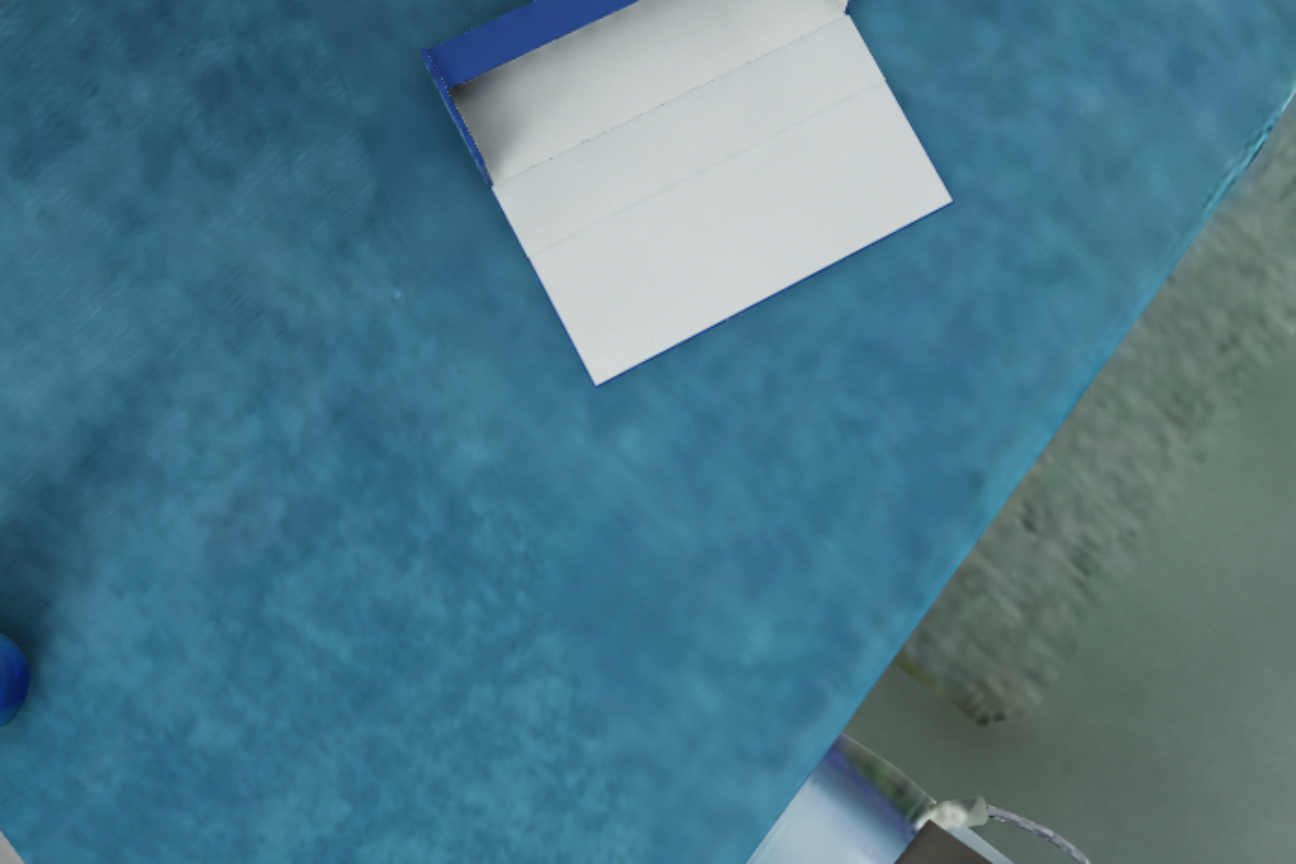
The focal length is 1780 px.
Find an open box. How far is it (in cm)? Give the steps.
Location: (751, 78)
Edges: (506, 220), (861, 36)
Apparent span = √((861 - 506)² + (220 - 36)²) = 400 px
Physical span ≈ 15.9 cm
Depth = focal length · physical span / apparent span = 1780 · 15.9 / 400 = 70.8 cm
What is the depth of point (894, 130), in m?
0.712
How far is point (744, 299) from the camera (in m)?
0.689
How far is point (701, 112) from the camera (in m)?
0.703
